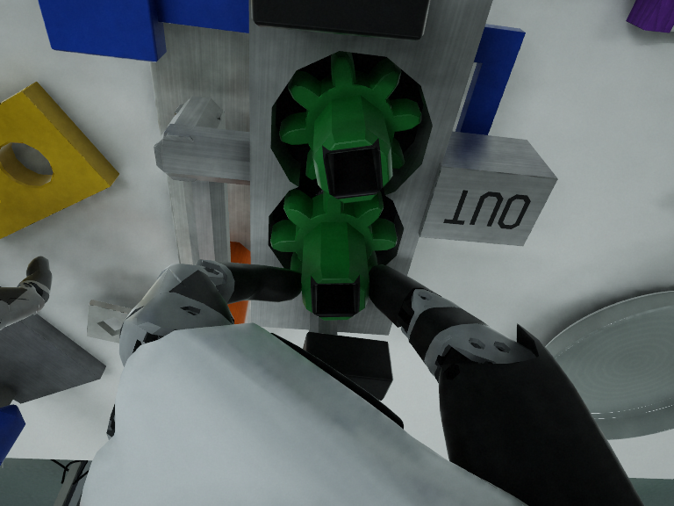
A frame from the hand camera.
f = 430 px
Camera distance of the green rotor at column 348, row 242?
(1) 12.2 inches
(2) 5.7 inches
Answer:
2
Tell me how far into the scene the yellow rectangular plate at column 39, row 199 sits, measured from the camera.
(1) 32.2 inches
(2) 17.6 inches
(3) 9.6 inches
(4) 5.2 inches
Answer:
3
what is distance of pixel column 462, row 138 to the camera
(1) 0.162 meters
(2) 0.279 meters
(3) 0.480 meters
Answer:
1
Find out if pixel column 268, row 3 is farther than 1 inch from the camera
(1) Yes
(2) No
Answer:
1
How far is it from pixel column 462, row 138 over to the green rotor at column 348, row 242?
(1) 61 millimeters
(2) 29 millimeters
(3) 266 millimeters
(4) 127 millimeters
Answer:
1
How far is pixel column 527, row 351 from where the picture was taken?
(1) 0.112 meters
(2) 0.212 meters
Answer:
1
